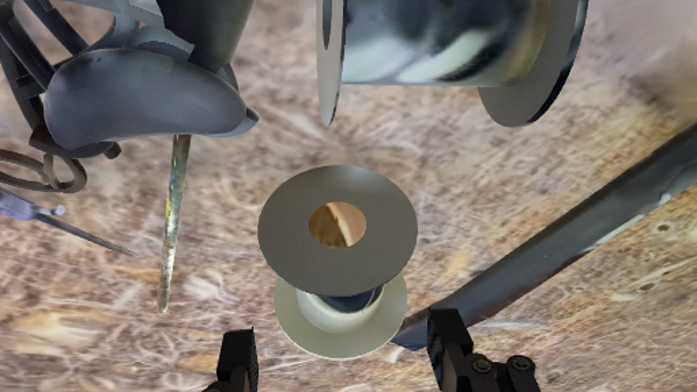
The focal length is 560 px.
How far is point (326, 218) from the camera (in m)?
0.195
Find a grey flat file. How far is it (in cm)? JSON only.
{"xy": [534, 267], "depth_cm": 26.2}
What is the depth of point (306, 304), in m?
0.200
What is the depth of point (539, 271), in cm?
26.5
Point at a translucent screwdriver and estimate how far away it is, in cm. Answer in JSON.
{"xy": [21, 206], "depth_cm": 19.0}
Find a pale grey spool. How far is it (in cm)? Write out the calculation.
Pixel: (361, 221)
Edge pixels: (322, 166), (367, 355)
Size in pixels = sqrt((367 - 322)^2 + (355 - 166)^2) = 194 px
Physical size: about 7.1 cm
Distance = focal length * physical size / size in pixels = 560 * 7.1 / 194 = 20.5 cm
